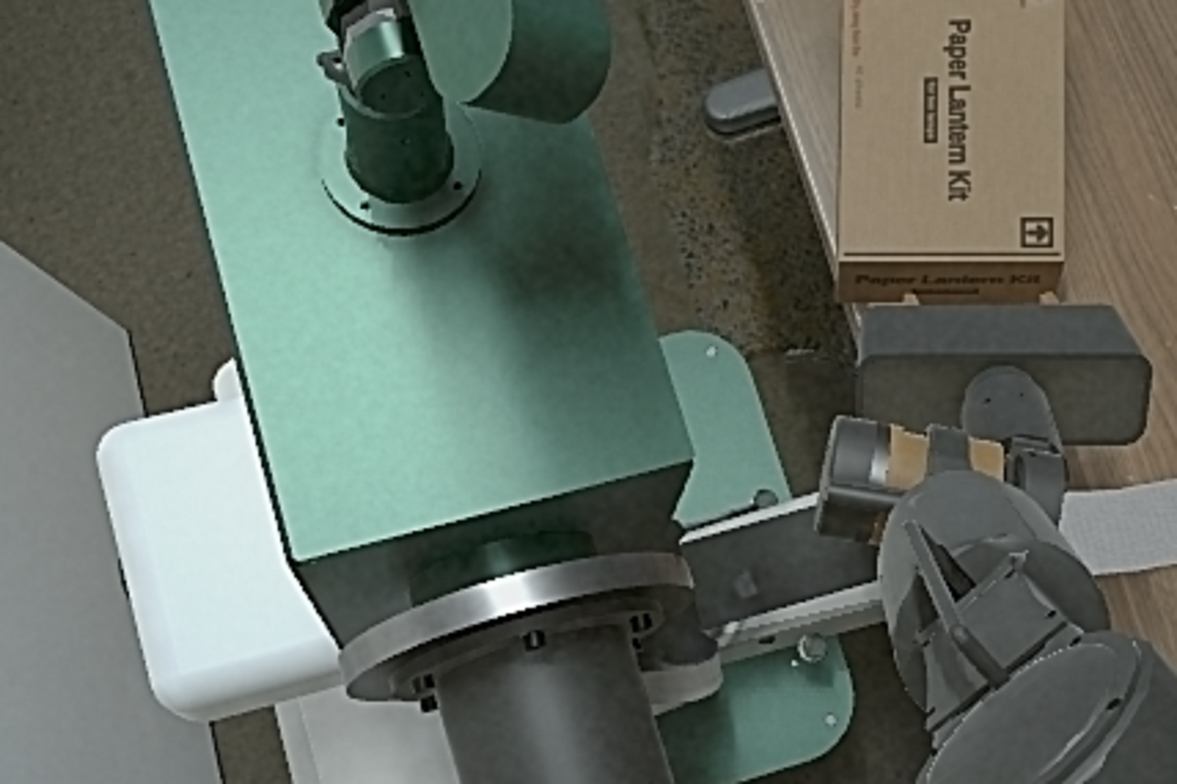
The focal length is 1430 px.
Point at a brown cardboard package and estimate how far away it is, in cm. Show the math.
Position in the image: (952, 75)
Edges: (839, 130), (1064, 130)
Apparent size = 1064 - 839 = 225 px
Real size ≈ 13.9 cm
Distance from the camera = focal length · real size / apparent size = 1430 · 13.9 / 225 = 88.3 cm
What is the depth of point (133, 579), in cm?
78.1
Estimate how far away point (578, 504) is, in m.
0.61
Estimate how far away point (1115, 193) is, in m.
0.95
